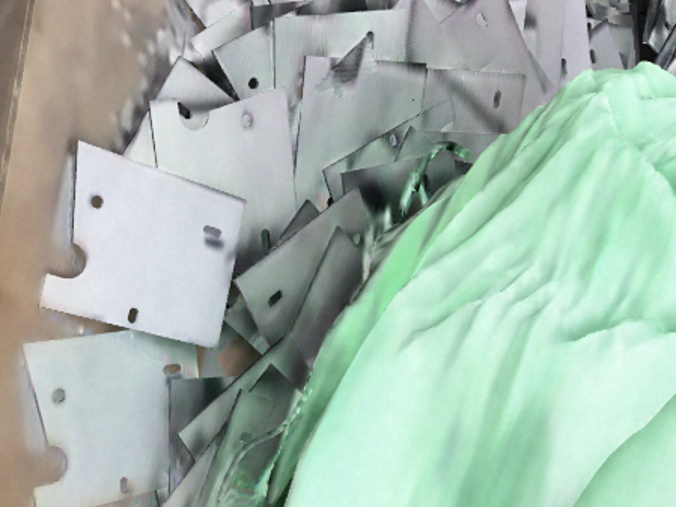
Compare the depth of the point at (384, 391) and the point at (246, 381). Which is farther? point at (246, 381)
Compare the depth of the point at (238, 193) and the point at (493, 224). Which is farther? point at (238, 193)
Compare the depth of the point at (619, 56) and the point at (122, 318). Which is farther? point at (619, 56)
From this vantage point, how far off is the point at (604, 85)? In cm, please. 32.5
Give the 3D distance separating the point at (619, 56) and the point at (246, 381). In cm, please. 26.0
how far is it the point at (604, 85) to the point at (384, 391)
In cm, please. 12.6
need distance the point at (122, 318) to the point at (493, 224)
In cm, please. 12.8
